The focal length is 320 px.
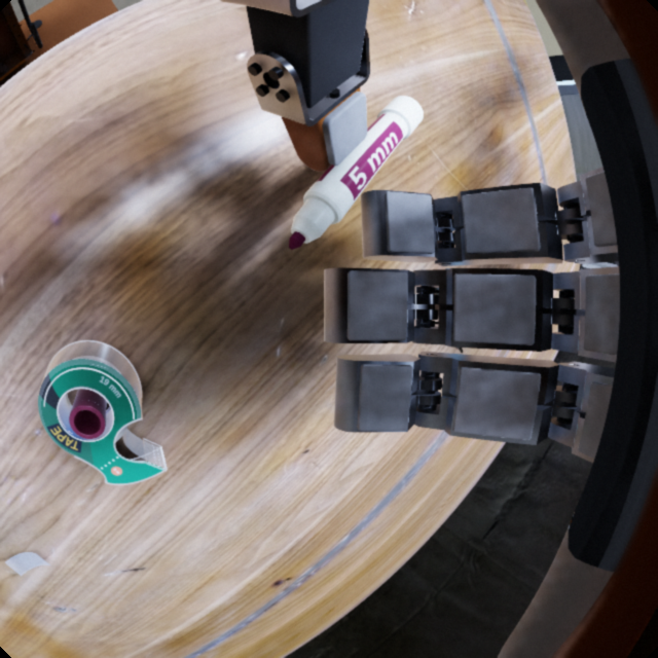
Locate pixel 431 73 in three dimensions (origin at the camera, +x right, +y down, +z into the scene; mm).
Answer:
(85, -213, 192)

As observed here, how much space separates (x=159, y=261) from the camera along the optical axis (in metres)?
0.137

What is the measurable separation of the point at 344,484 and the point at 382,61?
35.2 cm

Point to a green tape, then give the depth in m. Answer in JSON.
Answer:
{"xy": [108, 371], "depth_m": 0.115}

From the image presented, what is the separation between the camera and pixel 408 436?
0.988 feet

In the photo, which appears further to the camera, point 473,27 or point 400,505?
point 400,505

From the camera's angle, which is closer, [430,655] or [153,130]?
[153,130]

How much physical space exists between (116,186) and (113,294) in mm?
52

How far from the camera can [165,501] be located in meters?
0.170

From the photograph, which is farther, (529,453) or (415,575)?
(529,453)

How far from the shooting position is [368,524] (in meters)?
0.319

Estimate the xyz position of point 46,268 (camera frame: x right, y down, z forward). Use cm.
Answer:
(-13.3, -2.8, 10.4)

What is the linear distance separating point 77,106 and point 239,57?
0.290ft

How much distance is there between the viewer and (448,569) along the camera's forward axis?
44.3 cm

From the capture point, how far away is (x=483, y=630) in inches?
12.25

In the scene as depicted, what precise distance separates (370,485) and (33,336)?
30.6cm

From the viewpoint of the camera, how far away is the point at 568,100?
969 mm

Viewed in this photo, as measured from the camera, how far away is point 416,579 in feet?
1.498
